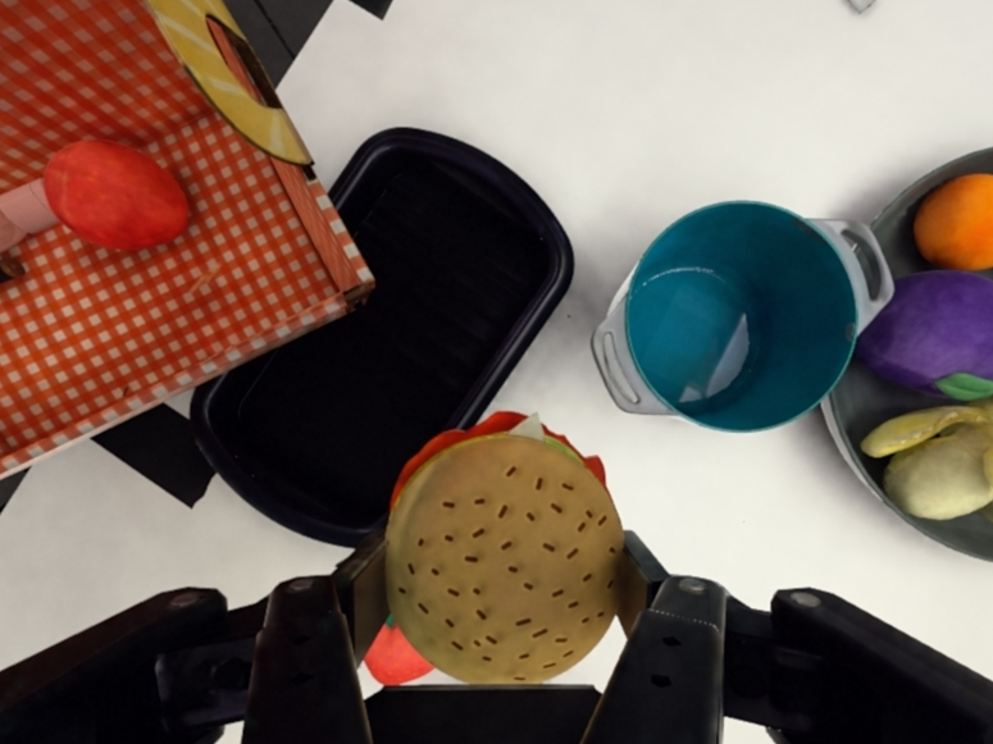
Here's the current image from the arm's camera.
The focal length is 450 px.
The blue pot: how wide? Measured across, the blue pot comes to 0.119 m.
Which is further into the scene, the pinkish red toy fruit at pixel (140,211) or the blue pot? Between the pinkish red toy fruit at pixel (140,211) and the blue pot, the more distant from the lens is the blue pot.
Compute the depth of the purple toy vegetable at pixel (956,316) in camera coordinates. The picture puts the purple toy vegetable at pixel (956,316) at a depth of 0.239 m.
